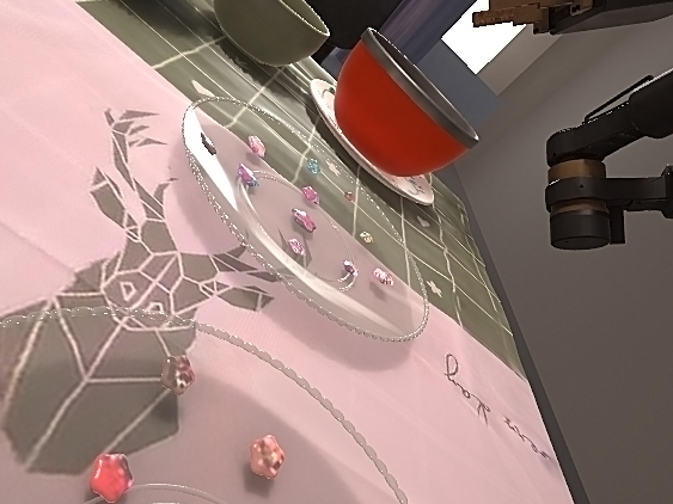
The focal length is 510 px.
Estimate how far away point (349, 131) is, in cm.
38.4
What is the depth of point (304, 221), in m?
0.242
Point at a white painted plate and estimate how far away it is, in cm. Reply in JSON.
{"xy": [399, 184], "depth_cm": 41.3}
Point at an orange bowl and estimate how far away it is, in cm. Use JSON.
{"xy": [397, 127], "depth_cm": 35.6}
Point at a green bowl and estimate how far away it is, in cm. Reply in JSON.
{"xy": [273, 4], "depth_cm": 33.4}
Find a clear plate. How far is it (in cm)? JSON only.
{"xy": [230, 154], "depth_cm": 23.1}
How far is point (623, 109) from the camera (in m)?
0.567
